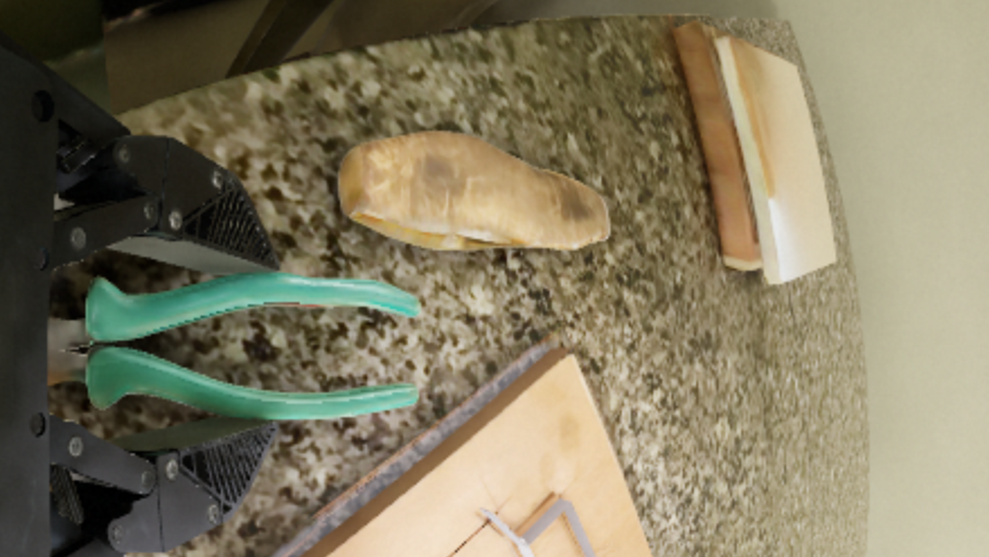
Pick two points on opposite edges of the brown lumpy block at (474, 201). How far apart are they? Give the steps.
True size ≈ 5.1 cm
Edge pixels: (474, 135), (474, 249)
Size in the image = 249 - 135 = 114 px
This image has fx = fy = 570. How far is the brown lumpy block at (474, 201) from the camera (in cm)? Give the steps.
Distance from the camera = focal length * true size / size in the image = 570 * 5.1 / 114 = 25.5 cm
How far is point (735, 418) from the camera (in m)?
0.409
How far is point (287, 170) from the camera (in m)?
0.219
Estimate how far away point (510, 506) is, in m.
0.260
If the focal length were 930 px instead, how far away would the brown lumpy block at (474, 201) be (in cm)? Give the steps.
Distance from the camera = focal length * true size / size in the image = 930 * 5.1 / 114 = 41.6 cm
